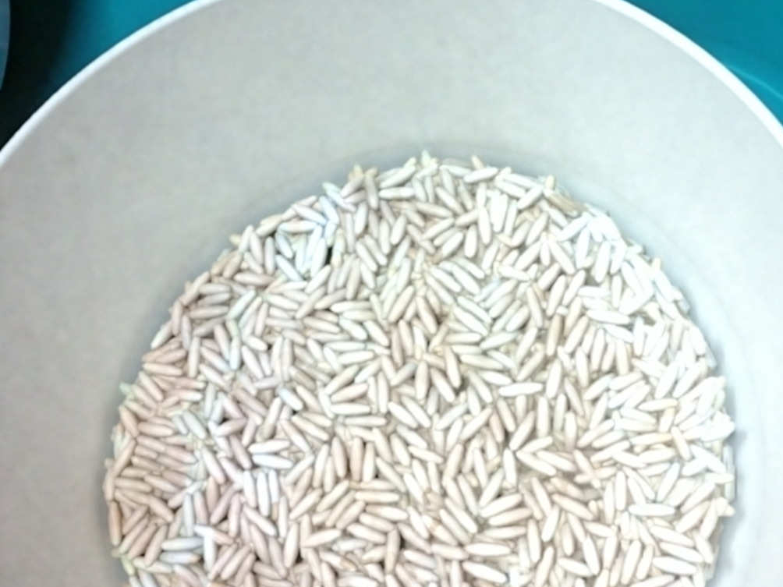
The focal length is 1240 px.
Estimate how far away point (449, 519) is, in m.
0.173
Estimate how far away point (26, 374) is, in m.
0.172
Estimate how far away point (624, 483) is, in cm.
17.3
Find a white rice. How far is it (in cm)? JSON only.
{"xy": [508, 503], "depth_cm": 17.2}
